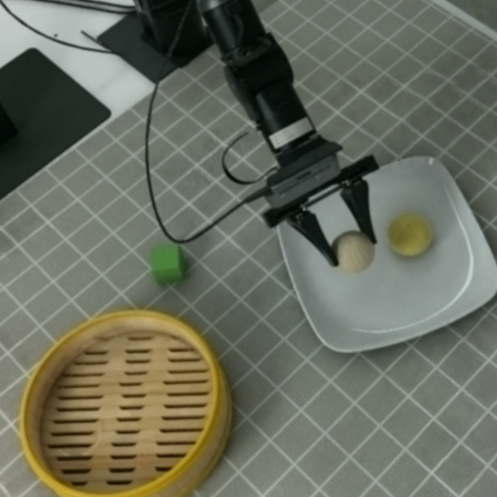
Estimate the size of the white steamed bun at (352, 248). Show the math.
Actual size ≈ 4.9 cm
Opposite edges: (349, 230), (358, 273)
Apparent size = √((358 - 349)² + (273 - 230)²) = 44 px
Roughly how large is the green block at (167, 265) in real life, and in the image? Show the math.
Actual size ≈ 4.7 cm
Opposite edges: (165, 245), (170, 282)
Apparent size = √((170 - 165)² + (282 - 245)²) = 37 px
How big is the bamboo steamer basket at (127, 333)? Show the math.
Actual size ≈ 21.5 cm
Opposite edges: (52, 488), (203, 338)
Apparent size = √((203 - 52)² + (488 - 338)²) = 213 px
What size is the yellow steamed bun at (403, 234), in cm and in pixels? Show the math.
Actual size ≈ 5.4 cm
Opposite edges: (387, 234), (431, 234)
Apparent size = 431 - 387 = 44 px
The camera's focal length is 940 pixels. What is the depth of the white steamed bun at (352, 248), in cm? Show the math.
Distance from the camera = focal length × actual size / apparent size = 940 × 4.9 / 44 = 104.7 cm
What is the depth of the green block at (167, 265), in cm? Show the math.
Distance from the camera = focal length × actual size / apparent size = 940 × 4.7 / 37 = 119.4 cm
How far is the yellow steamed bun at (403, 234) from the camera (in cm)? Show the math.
Distance from the camera = focal length × actual size / apparent size = 940 × 5.4 / 44 = 115.4 cm
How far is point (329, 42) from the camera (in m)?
1.37
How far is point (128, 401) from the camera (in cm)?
105.0
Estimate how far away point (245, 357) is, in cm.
109.8
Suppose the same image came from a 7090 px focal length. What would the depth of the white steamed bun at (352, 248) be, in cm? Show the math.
Distance from the camera = focal length × actual size / apparent size = 7090 × 4.9 / 44 = 789.6 cm
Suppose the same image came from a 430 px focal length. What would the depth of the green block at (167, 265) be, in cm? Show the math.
Distance from the camera = focal length × actual size / apparent size = 430 × 4.7 / 37 = 54.6 cm
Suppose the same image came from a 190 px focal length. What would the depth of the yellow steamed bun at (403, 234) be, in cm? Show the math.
Distance from the camera = focal length × actual size / apparent size = 190 × 5.4 / 44 = 23.3 cm
